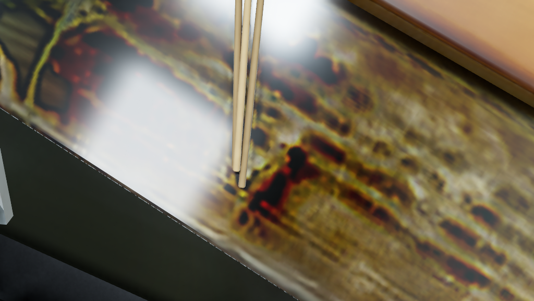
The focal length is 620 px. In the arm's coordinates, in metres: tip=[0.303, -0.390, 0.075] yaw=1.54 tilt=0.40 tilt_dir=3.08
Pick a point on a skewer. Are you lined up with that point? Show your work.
Skewer: pixel (242, 169)
Going straight down, the gripper lands at: (285, 124)
Error right in the image ~ -0.014 m
Error up in the image ~ -0.014 m
Image right, in the arm's axes = (cos(yaw), sin(yaw)) = (cos(1.54), sin(1.54)) = (0.031, 1.000)
Image up, in the arm's axes = (-sin(yaw), cos(yaw)) = (-1.000, 0.031)
Move = error right * image right + error up * image up = -0.014 * (0.031, 1.000) + (-0.014) * (-1.000, 0.031) = (0.014, -0.014) m
Target = tip + move = (0.303, -0.390) + (0.014, -0.014) = (0.317, -0.404) m
Distance to move = sqrt(0.014**2 + (-0.014)**2) = 0.01980 m
Lined up (within 0.02 m)? 0.01980 < 0.02, so yes
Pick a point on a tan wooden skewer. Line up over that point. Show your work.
Tan wooden skewer: pixel (236, 162)
Going straight down, the gripper lands at: (285, 124)
Error right in the image ~ -0.016 m
Error up in the image ~ -0.011 m
Image right, in the arm's axes = (cos(yaw), sin(yaw)) = (cos(1.54), sin(1.54)) = (0.031, 1.000)
Image up, in the arm's axes = (-sin(yaw), cos(yaw)) = (-1.000, 0.031)
Move = error right * image right + error up * image up = -0.016 * (0.031, 1.000) + (-0.011) * (-1.000, 0.031) = (0.011, -0.016) m
Target = tip + move = (0.303, -0.390) + (0.011, -0.016) = (0.314, -0.406) m
Distance to move = sqrt(0.011**2 + (-0.016)**2) = 0.019 m
Already lined up (within 0.02 m)? 0.019 < 0.02, so yes
